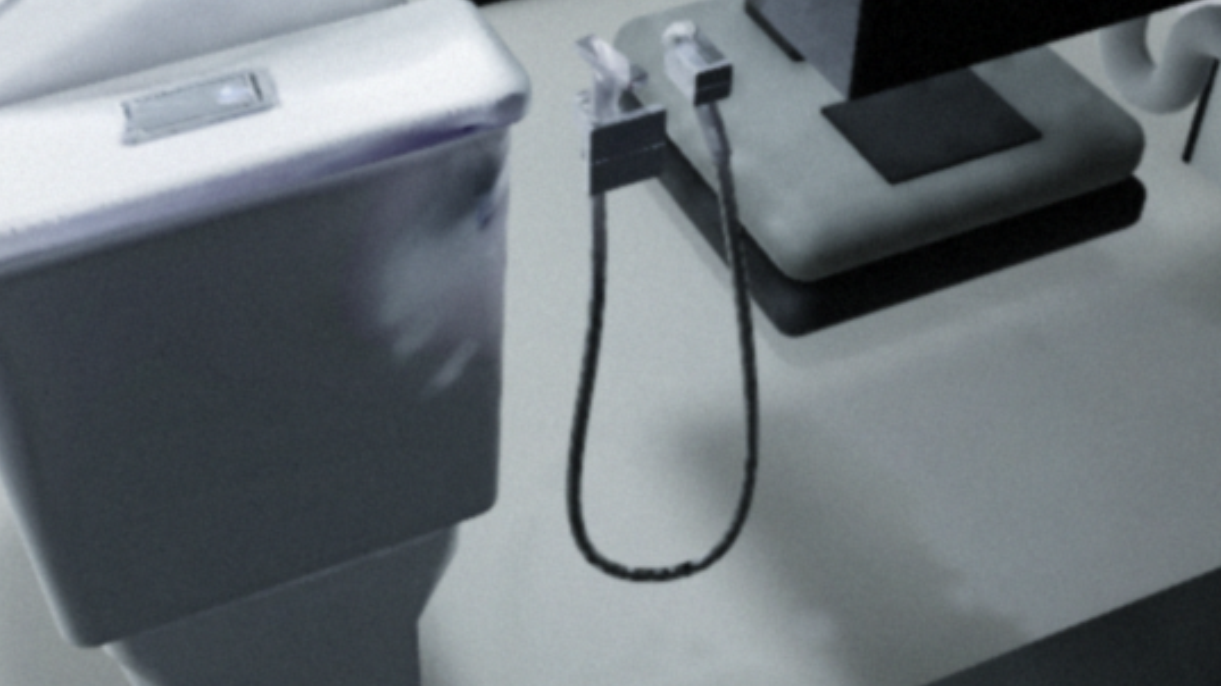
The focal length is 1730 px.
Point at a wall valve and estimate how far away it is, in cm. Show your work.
Pixel: (617, 148)
Opposite edges: (607, 43), (631, 183)
Span in pixels = sqrt((631 - 607)^2 + (183 - 43)^2) = 142 px
True span: about 8.9 cm
Distance from the camera = focal length * true span / span in pixels = 1730 * 8.9 / 142 = 108.4 cm
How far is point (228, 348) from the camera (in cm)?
105.0
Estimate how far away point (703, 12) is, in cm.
214.8
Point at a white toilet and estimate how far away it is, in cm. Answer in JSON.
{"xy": [239, 439], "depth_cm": 110.3}
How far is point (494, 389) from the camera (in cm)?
117.4
